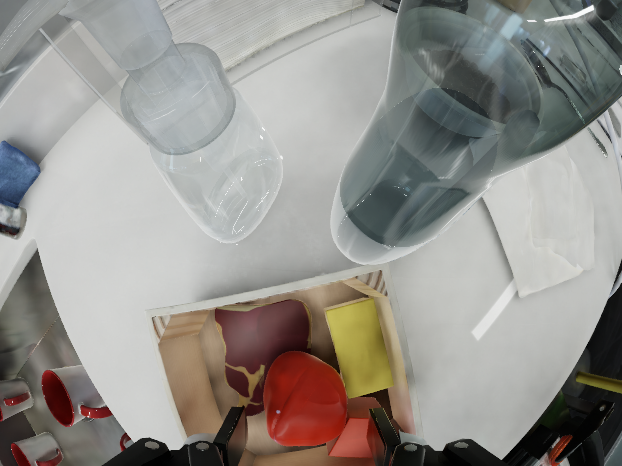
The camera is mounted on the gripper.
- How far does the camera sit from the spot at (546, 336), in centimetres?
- Roughly 17.5 centimetres.
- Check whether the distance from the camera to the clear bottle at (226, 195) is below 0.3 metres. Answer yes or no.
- Yes
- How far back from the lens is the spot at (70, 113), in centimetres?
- Close to 20.9 centimetres.
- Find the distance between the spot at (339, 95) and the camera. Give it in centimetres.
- I'd say 22.1 centimetres.
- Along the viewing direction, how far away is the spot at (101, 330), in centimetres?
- Depth: 17.8 centimetres.
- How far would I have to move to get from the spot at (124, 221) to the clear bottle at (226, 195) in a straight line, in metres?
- Approximately 0.143 metres.
